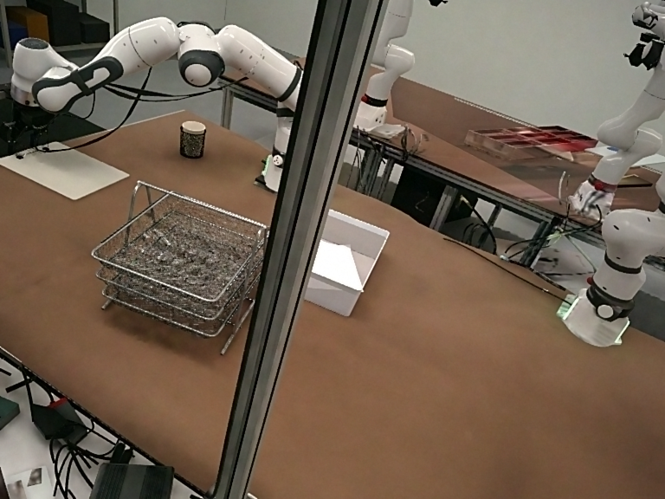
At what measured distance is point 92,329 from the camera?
101.7cm

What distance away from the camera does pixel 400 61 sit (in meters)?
2.26

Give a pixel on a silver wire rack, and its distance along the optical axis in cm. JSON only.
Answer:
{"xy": [150, 279], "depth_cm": 90.9}

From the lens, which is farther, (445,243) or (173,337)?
(445,243)

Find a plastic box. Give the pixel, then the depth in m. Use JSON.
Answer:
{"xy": [326, 292], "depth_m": 1.204}

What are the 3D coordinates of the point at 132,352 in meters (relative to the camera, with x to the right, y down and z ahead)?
(-0.413, 0.212, 0.995)

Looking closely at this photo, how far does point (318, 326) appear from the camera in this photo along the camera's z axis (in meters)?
1.18

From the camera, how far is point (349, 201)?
174.5cm

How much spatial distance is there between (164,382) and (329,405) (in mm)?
335

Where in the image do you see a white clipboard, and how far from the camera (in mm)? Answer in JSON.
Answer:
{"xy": [64, 172], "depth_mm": 1466}

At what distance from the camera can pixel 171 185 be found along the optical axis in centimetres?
155.2

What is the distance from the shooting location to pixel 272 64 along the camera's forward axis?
1.38 m

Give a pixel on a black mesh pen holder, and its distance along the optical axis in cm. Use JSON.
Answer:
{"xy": [190, 139], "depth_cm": 168.6}

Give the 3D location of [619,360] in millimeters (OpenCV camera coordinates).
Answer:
(805, 312, 1348)

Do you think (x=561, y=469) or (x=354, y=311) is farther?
(x=354, y=311)

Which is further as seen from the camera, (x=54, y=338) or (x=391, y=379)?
(x=391, y=379)

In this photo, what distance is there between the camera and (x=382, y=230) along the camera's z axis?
142.8 centimetres

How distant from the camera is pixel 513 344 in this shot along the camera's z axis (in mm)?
1300

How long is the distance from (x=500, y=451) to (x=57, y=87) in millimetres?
1399

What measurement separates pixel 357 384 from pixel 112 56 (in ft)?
3.43

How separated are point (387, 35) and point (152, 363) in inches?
72.09
